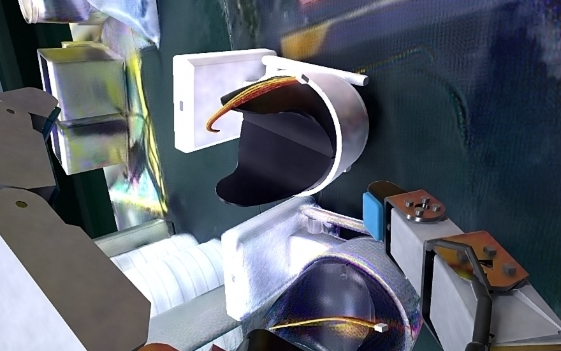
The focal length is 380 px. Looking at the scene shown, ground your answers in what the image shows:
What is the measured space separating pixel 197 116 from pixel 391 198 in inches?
10.05

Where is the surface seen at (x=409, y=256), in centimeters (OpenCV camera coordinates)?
(5.6, 3.5, 16.8)

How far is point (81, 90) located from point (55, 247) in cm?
81.5

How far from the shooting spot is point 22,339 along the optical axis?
89 mm

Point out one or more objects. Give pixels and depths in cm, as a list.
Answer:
- rectangular box (88, 90): 80.7 cm

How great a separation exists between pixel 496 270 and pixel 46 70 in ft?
3.092

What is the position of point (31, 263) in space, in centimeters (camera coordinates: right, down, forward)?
(-6.0, 2.1, 9.0)

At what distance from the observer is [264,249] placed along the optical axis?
39.6 centimetres

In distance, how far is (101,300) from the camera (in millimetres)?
93

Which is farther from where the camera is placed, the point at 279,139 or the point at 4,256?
the point at 279,139

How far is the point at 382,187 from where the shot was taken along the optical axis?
20.4 centimetres

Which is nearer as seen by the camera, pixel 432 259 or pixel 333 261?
pixel 432 259

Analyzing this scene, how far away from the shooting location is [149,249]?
28.62 inches

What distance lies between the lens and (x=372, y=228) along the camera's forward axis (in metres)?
0.201

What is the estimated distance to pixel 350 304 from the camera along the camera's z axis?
1.045 feet

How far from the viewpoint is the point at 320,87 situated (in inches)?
11.81

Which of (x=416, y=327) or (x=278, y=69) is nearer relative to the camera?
(x=416, y=327)

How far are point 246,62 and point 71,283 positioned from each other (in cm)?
35.2
